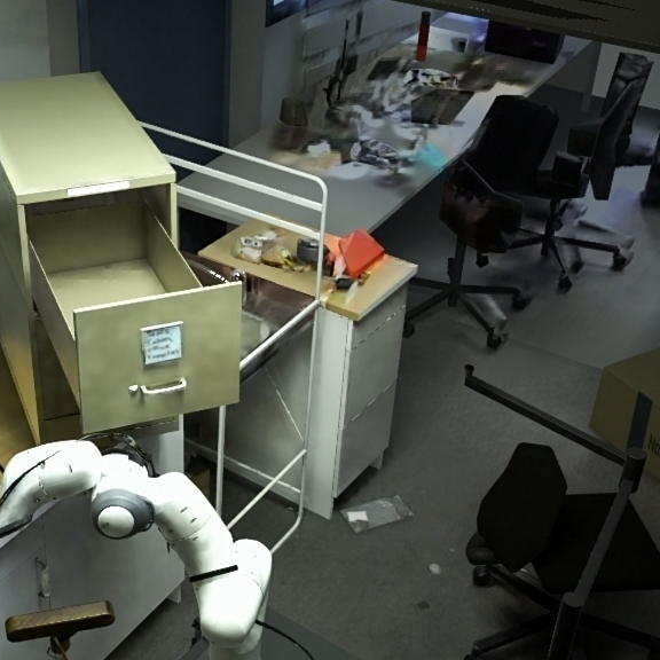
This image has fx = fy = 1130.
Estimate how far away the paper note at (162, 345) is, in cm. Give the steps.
True size ≈ 7.5 cm
Endpoints: (145, 348), (180, 342)
Size in pixels = √((180 − 145)² + (348 − 342)²) = 36 px
Distance from the camera = focal length × true size ÷ size in pixels = 1130 × 7.5 ÷ 36 = 235.4 cm
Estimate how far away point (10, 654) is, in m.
2.988
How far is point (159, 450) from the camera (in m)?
3.291
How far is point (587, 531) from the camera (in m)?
3.420
